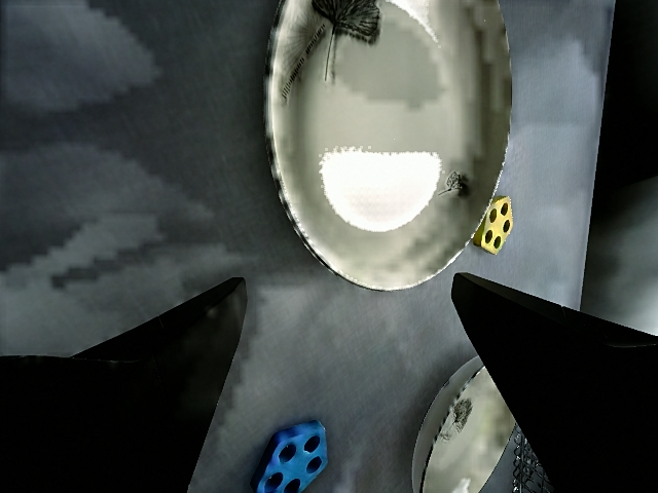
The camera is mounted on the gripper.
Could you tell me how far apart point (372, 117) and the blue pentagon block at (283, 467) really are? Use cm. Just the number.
21.3
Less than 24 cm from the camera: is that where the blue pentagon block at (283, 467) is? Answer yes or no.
Yes.
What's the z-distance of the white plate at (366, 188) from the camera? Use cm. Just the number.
17.9
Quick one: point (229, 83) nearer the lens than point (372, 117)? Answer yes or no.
Yes.
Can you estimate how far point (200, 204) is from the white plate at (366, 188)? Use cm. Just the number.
9.0
